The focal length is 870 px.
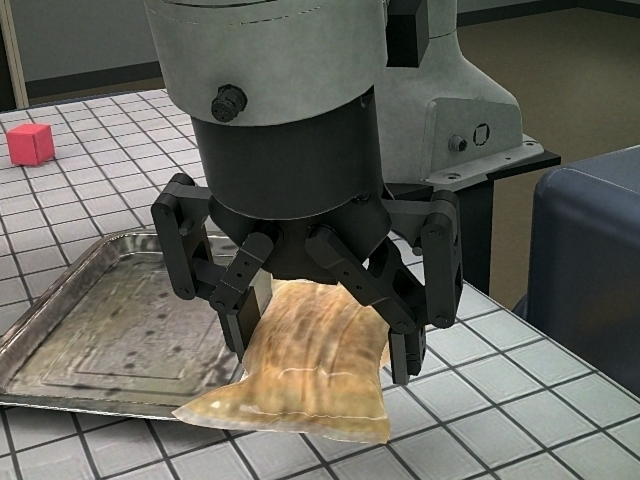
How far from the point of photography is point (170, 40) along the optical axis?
12.03 inches

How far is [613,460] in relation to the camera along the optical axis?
478mm

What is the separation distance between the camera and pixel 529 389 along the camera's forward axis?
541mm

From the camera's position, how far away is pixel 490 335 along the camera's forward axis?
60.1 cm

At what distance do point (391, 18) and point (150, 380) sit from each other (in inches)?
11.61

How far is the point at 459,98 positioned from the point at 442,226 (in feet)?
1.676

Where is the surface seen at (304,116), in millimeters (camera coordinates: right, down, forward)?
(-6, -44, 311)

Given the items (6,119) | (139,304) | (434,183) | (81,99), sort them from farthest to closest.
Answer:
1. (81,99)
2. (6,119)
3. (434,183)
4. (139,304)

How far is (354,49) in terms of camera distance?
1.010 feet

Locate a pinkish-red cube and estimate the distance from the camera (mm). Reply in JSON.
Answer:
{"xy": [31, 149], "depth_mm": 951}

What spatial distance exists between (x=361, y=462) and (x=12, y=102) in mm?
1426

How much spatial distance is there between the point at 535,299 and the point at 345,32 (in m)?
0.594

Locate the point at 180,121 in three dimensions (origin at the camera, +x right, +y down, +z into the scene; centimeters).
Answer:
(-17.5, -14.9, 109.6)

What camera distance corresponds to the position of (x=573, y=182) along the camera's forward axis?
30.83 inches

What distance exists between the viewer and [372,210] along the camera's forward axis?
364 mm

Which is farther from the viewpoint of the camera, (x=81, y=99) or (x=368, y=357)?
(x=81, y=99)

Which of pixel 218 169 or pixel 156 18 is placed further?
pixel 218 169

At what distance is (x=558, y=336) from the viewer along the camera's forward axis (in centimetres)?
83.0
